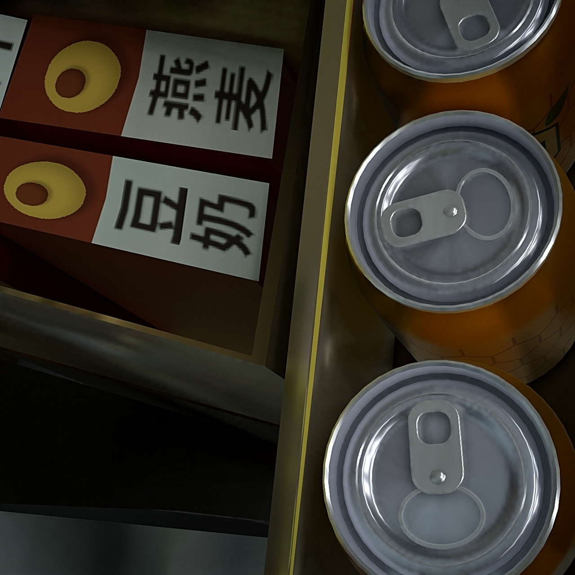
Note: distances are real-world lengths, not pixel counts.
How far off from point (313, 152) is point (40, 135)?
138 millimetres

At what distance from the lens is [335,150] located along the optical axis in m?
0.24

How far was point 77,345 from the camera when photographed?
0.35 meters

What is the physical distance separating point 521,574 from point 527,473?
0.076ft

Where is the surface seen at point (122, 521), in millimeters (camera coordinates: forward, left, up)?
(1085, 209, -297)

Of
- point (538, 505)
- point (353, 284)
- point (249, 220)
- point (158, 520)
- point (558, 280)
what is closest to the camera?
point (538, 505)

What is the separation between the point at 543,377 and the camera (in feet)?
0.96

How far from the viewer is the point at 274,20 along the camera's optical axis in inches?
12.15

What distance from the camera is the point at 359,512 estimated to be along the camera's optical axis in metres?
0.21

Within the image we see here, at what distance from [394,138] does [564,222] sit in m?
0.05

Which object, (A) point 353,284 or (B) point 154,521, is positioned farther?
(B) point 154,521

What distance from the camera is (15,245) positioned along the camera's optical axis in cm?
35.3

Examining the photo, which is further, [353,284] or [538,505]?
[353,284]

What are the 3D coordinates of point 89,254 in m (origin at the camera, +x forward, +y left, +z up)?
(0.323, 0.075, 0.013)

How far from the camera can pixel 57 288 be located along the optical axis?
15.10 inches

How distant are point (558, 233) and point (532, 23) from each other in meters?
0.06

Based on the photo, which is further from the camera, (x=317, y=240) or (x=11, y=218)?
(x=11, y=218)

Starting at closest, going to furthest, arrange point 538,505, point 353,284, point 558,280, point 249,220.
point 538,505 < point 558,280 < point 353,284 < point 249,220

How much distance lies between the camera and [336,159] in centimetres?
24.5

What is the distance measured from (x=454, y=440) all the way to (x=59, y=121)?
0.629 ft

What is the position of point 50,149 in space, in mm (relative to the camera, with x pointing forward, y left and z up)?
(312, 86, 50)

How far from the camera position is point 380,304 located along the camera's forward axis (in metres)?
0.23
